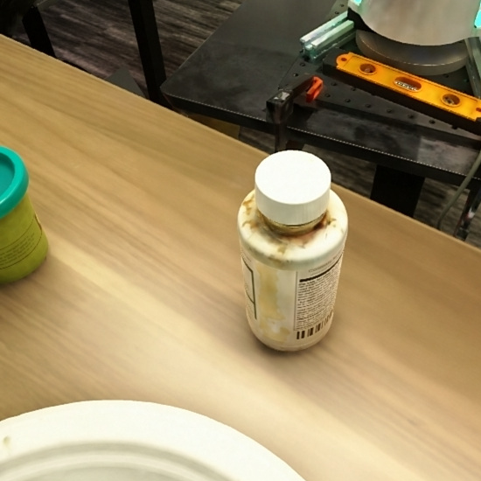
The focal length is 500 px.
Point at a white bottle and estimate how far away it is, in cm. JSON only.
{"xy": [280, 280], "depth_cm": 18.3}
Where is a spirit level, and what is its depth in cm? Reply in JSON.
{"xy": [384, 83], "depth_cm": 59.3}
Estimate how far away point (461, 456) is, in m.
0.20
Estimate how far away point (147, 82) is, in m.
1.48
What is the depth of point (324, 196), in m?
0.17
